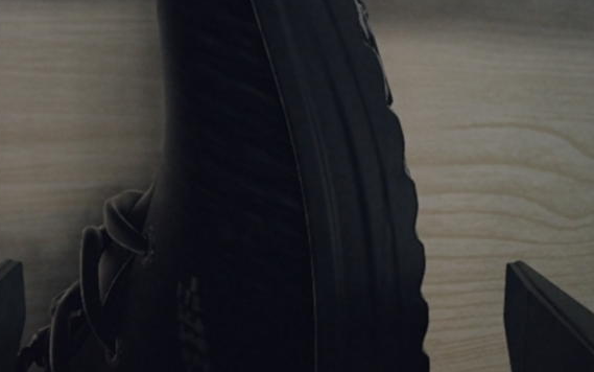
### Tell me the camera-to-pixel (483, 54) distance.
Approximately 24.0 cm

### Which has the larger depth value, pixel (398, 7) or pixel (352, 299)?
Pixel (398, 7)

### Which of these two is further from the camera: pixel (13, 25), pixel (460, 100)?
Pixel (460, 100)

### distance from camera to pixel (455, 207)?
Approximately 25.8 cm

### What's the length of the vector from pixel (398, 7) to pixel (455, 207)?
Approximately 7.4 cm

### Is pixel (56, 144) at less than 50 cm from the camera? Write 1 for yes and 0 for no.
1

